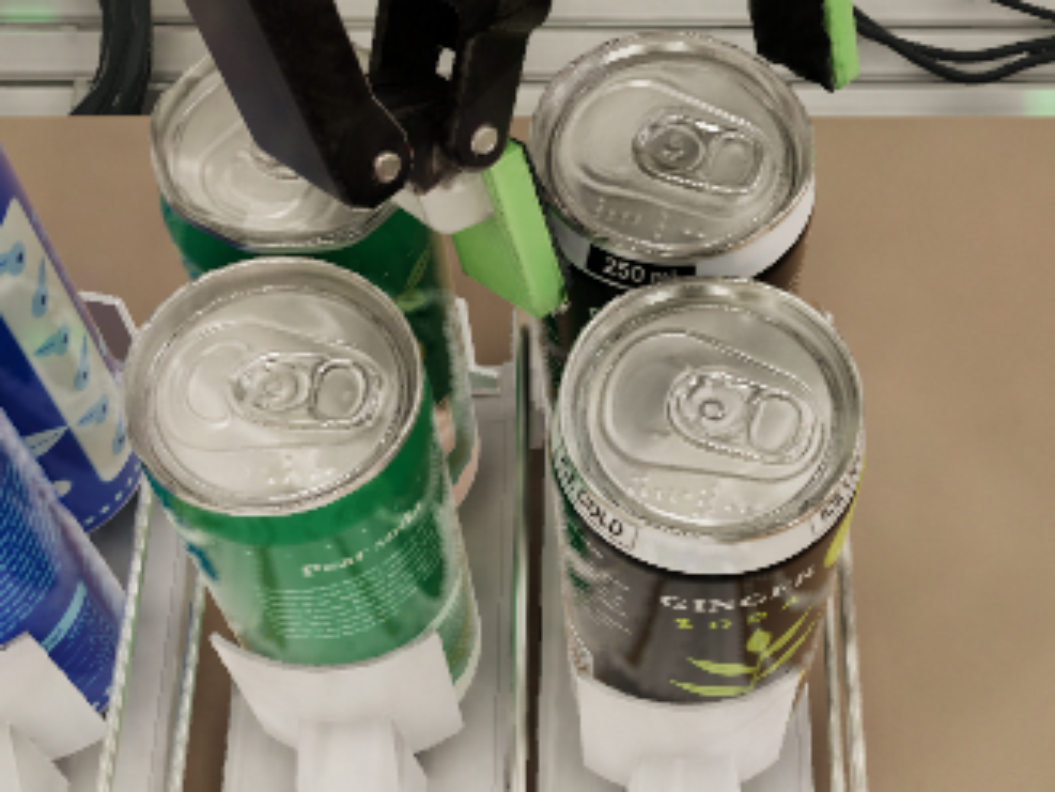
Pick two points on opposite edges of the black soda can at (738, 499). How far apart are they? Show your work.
True size ≈ 5.3 cm
Endpoints: (552, 482), (852, 510)
Size in pixels = sqrt((852 - 552)^2 + (510 - 482)^2) = 301 px
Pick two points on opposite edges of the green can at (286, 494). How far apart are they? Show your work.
True size ≈ 5.0 cm
Endpoints: (168, 519), (445, 461)
Size in pixels = sqrt((445 - 168)^2 + (519 - 461)^2) = 283 px
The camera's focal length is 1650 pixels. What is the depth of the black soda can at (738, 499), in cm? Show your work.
Depth = focal length * true size / size in pixels = 1650 * 5.3 / 301 = 29.1 cm
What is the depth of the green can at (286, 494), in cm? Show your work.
Depth = focal length * true size / size in pixels = 1650 * 5.0 / 283 = 29.2 cm
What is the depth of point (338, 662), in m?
0.336
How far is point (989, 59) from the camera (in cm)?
69.6
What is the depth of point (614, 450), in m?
0.285
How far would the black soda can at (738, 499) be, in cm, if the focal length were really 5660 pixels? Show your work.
Depth = focal length * true size / size in pixels = 5660 * 5.3 / 301 = 99.7 cm
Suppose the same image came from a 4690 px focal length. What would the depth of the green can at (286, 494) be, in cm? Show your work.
Depth = focal length * true size / size in pixels = 4690 * 5.0 / 283 = 82.9 cm
